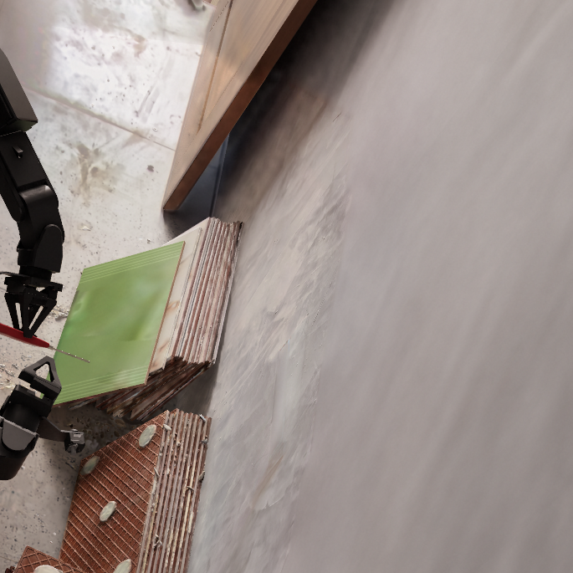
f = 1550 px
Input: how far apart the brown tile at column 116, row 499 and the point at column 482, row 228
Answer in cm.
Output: About 107 centimeters.
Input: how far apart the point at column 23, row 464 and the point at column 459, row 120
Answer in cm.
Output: About 116 centimeters.
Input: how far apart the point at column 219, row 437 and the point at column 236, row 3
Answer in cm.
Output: About 141 centimeters.
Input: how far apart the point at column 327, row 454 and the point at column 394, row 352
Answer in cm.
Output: About 20 centimeters.
